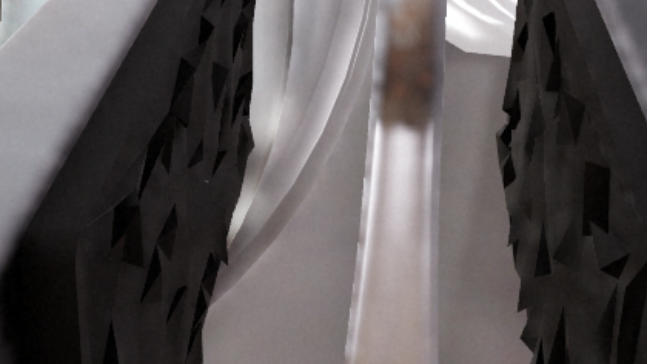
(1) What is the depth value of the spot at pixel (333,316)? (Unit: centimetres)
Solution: 12.6 centimetres.
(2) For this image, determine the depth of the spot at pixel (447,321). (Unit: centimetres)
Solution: 12.5 centimetres.
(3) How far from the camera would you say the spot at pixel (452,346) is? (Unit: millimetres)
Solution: 126 millimetres.
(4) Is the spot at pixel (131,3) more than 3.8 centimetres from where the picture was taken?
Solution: Yes.
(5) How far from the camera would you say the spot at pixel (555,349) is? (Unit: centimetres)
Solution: 6.2 centimetres.
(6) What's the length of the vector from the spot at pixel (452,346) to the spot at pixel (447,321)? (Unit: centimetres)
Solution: 0.3 centimetres.
